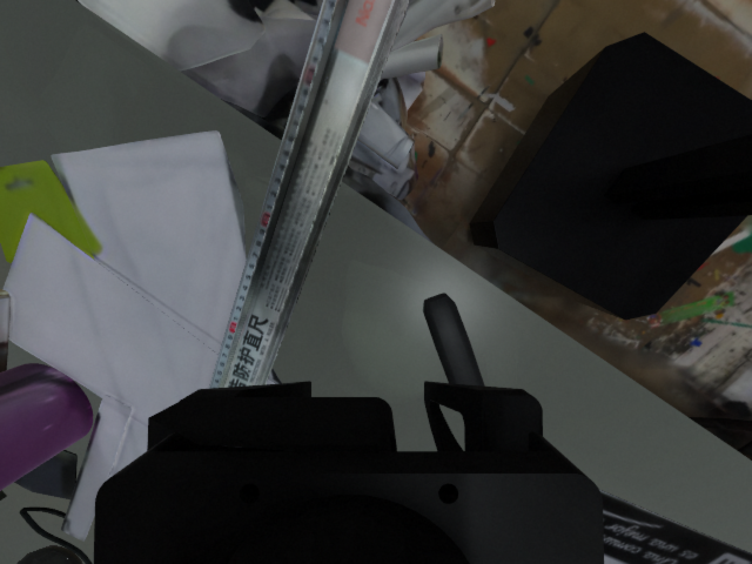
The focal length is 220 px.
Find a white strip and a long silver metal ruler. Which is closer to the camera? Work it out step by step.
White strip: pixel (102, 427), depth ≈ 23.0 cm
Long silver metal ruler: pixel (335, 72), depth ≈ 14.4 cm
Compare the depths: 14.4 < 23.0
Closer to the camera: long silver metal ruler
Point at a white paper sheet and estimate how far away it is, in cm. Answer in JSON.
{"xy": [62, 282], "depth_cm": 19.6}
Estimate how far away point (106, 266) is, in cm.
19.0
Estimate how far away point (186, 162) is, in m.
0.165
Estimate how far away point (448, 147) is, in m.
0.848
